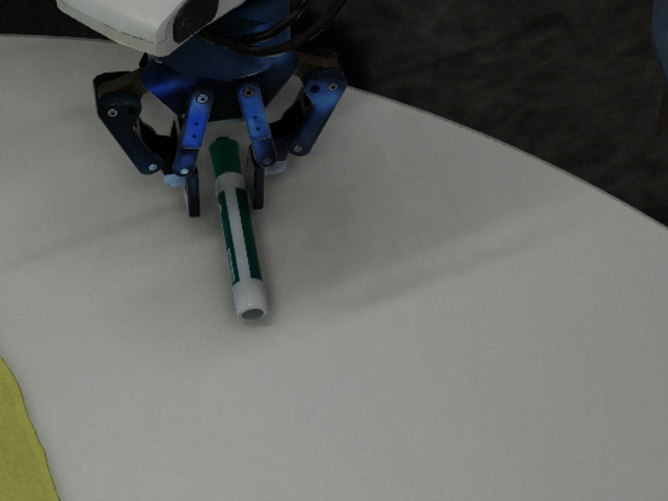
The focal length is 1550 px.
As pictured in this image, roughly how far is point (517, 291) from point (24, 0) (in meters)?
1.176

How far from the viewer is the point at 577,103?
1.862 meters

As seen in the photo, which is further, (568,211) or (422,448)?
(568,211)

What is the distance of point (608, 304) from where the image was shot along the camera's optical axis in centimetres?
89.6

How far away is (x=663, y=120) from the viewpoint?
1.452 metres

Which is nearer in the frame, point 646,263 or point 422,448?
point 422,448

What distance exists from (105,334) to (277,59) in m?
0.187

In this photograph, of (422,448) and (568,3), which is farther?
(568,3)

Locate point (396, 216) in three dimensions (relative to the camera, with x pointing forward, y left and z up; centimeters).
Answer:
(92.2, -3.7, 2.1)

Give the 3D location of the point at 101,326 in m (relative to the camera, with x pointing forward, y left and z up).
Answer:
(0.879, 0.132, -0.043)

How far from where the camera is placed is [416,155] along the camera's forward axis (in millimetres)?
945

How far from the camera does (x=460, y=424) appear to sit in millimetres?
855

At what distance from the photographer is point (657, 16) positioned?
1.211m

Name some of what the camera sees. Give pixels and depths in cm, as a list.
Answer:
- green marker (231, 209): 90.0 cm

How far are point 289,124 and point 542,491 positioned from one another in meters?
0.247

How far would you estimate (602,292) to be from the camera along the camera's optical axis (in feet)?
2.954

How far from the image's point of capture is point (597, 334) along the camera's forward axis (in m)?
0.886

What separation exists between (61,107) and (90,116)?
0.020 meters
